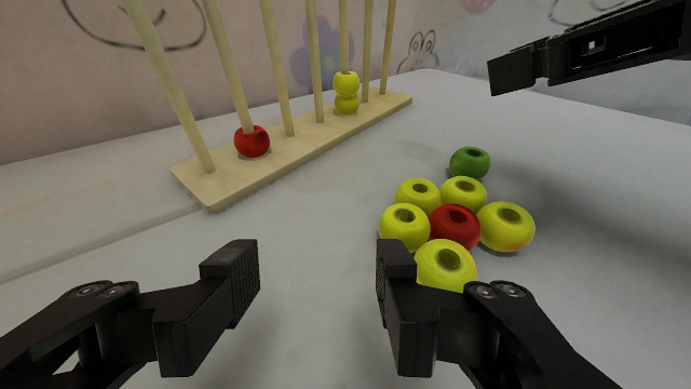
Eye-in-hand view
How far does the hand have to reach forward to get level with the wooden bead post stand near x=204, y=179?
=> 10.0 cm more.
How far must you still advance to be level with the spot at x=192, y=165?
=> The spot at x=192, y=165: 11.6 cm.
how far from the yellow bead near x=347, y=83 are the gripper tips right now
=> The yellow bead near x=347, y=83 is 20.7 cm away.
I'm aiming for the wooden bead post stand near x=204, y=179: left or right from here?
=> The answer is left.
